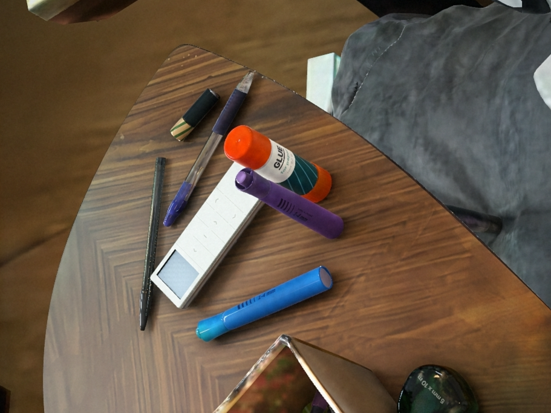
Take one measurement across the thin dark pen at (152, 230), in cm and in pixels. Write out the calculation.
Physical size ~ 11.4 cm
Edge pixels: (146, 290), (161, 156)
Size in the image = sqrt((161 - 146)**2 + (290 - 156)**2) = 135 px
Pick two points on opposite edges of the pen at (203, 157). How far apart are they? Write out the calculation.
Physical size ~ 14.4 cm
Edge pixels: (166, 226), (251, 71)
Size in the image = sqrt((251 - 166)**2 + (226 - 71)**2) = 177 px
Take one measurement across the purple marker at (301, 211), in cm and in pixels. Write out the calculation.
Physical size ~ 1.8 cm
Edge pixels: (296, 221), (308, 199)
Size in the image = sqrt((308 - 296)**2 + (221 - 199)**2) = 25 px
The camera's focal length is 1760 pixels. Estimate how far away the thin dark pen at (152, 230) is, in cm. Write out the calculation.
Depth = focal length * physical size / size in the image = 1760 * 11.4 / 135 = 148.6 cm
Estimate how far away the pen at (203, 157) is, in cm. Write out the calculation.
Depth = focal length * physical size / size in the image = 1760 * 14.4 / 177 = 143.2 cm
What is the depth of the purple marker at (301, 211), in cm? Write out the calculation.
Depth = focal length * physical size / size in the image = 1760 * 1.8 / 25 = 126.7 cm
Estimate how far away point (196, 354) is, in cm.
138.1
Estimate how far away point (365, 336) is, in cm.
129.5
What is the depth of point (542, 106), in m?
1.838
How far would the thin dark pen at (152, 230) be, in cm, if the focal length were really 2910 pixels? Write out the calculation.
Depth = focal length * physical size / size in the image = 2910 * 11.4 / 135 = 245.7 cm
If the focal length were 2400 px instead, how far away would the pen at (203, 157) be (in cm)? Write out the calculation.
Depth = focal length * physical size / size in the image = 2400 * 14.4 / 177 = 195.3 cm
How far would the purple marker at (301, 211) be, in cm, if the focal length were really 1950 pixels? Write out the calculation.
Depth = focal length * physical size / size in the image = 1950 * 1.8 / 25 = 140.4 cm
